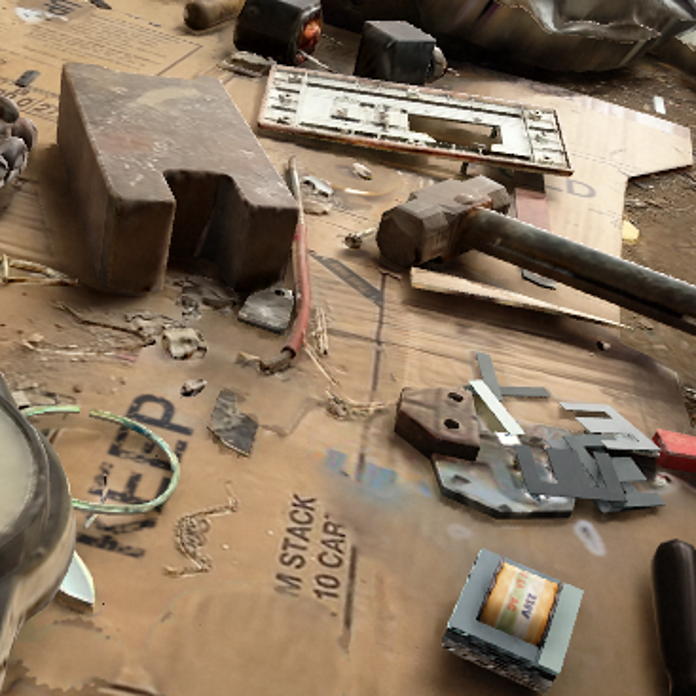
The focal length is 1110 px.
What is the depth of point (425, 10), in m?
1.061
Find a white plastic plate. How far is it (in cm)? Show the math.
Position in the image: (533, 135)
Edges: (262, 101), (568, 148)
Span in the image = √((568 - 262)² + (148 - 101)²) = 310 px
Physical span ≈ 24.4 cm
Depth = focal length × physical span / span in the image = 1110 × 24.4 / 310 = 87.4 cm
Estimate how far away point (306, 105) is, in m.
0.868
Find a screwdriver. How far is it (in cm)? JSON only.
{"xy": [685, 611], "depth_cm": 44.6}
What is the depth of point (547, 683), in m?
0.408
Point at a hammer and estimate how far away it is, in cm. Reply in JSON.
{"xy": [488, 230], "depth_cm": 69.2}
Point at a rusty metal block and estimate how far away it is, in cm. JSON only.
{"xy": [135, 158], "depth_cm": 60.7}
